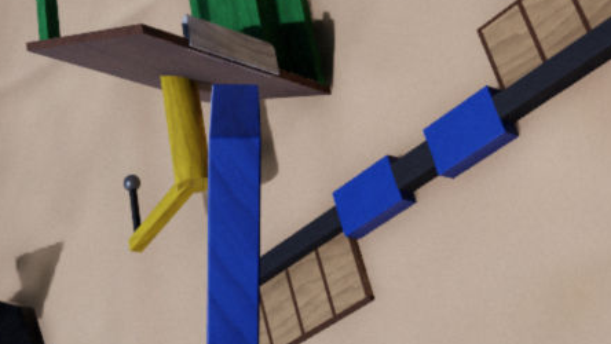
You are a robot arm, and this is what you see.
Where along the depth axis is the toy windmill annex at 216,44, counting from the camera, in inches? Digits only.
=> 14.6
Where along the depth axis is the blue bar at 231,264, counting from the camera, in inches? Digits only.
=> 4.8
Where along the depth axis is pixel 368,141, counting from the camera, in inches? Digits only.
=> 15.4
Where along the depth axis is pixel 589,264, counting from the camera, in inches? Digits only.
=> 12.6
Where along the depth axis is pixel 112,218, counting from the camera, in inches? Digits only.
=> 19.8
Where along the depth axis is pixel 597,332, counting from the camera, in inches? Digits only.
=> 12.4
